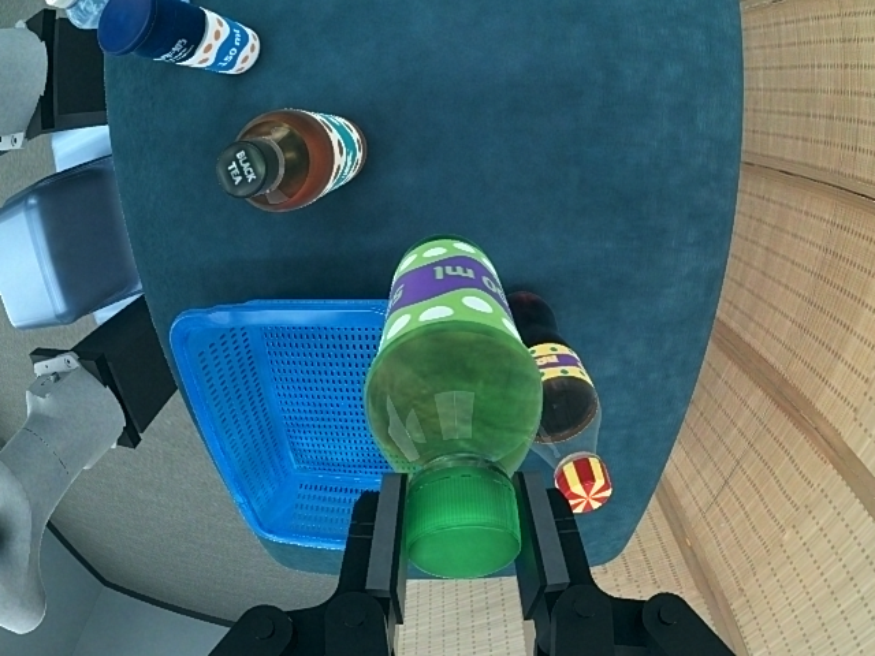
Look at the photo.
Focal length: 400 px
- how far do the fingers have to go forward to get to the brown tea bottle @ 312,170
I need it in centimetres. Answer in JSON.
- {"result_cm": 15.3}
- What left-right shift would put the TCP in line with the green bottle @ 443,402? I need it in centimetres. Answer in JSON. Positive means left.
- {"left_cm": 0.5}
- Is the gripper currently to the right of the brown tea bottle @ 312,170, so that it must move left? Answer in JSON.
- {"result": true}
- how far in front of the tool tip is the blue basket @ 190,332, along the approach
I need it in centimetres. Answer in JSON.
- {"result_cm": 21.2}
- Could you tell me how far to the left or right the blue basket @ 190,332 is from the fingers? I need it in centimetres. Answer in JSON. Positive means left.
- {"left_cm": 23.2}
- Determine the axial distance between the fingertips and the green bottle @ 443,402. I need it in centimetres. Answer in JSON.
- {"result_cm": 2.2}
